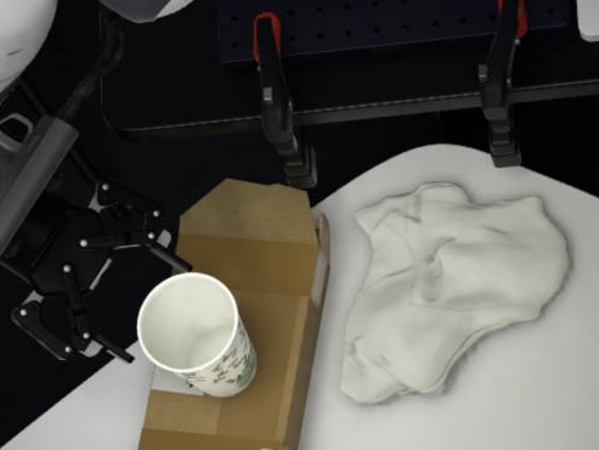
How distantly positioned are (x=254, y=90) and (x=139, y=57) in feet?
0.355

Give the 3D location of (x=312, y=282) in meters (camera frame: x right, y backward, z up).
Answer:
(0.011, -2.875, -0.049)

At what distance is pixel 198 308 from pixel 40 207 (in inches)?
6.90

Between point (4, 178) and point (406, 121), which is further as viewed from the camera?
point (406, 121)

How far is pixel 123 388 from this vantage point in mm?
2938

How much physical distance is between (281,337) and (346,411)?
9.1 cm

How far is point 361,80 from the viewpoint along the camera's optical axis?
2.847 metres

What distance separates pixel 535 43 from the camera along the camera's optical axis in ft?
9.287

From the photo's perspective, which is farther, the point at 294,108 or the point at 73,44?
the point at 73,44

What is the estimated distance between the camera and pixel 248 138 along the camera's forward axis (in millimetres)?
3788

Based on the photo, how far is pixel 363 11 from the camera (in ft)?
9.368

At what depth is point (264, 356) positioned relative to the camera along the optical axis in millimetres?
2861

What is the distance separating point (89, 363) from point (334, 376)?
2.815ft

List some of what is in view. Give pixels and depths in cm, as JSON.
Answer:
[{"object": "paper cup", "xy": [170, 319], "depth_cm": 281.9}, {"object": "crumpled white cloth", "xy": [399, 341], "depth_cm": 286.7}]

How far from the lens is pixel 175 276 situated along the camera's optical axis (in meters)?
2.779

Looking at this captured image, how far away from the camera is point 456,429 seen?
287.0cm

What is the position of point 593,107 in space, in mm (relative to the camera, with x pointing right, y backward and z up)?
(326, -3727, 130)

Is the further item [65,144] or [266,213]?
[266,213]
